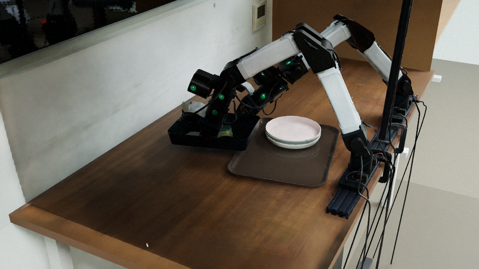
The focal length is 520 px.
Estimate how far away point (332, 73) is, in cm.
135.1
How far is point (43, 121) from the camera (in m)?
1.399
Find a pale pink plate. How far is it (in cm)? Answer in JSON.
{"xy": [287, 128], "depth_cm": 176.9}
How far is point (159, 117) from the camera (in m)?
1.891
